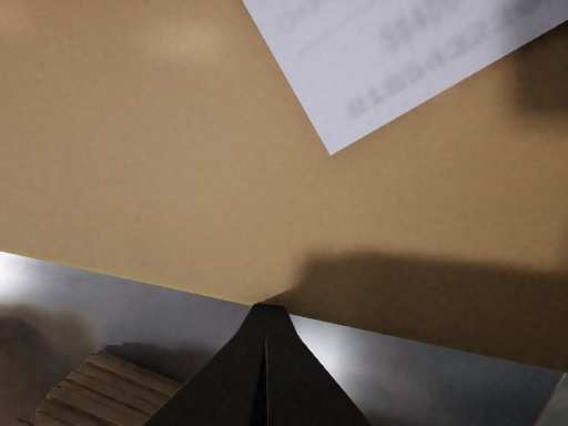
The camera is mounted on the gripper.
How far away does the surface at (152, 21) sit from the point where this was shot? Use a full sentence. Seen from the camera, the surface at (152, 21) lies at a depth of 73 millimetres.
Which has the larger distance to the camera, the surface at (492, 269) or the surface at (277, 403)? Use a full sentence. Comparing how far the surface at (492, 269) and the surface at (277, 403) are from the camera, the farther is the surface at (492, 269).
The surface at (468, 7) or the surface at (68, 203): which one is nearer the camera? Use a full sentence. Of the surface at (468, 7) and the surface at (68, 203), nearest the camera position is the surface at (468, 7).
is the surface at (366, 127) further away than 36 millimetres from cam Yes
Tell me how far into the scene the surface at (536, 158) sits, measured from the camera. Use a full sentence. The camera sees the surface at (536, 158) at a depth of 70 millimetres.
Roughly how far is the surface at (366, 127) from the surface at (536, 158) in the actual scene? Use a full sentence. The estimated distance from the surface at (536, 158) to the surface at (366, 127) is 37 millimetres.
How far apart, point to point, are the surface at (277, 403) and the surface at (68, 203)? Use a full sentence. The surface at (277, 403) and the surface at (68, 203) are 80 millimetres apart.
